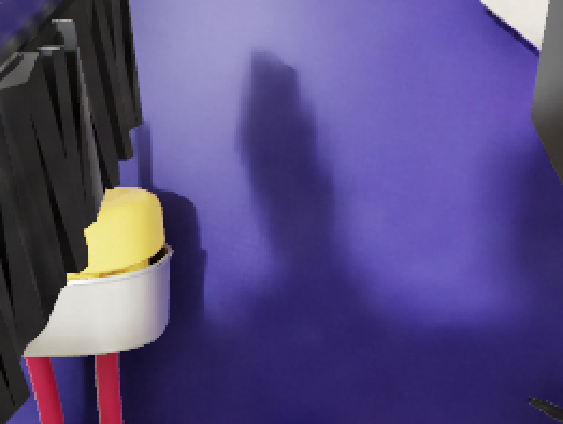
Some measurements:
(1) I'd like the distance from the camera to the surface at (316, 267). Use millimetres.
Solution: 138
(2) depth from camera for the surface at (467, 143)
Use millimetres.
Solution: 132
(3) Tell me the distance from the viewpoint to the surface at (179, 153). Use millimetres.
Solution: 137
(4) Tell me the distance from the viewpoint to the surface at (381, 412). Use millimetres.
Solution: 141
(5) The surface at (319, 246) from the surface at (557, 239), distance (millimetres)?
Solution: 44
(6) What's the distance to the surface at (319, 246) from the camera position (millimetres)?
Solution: 137
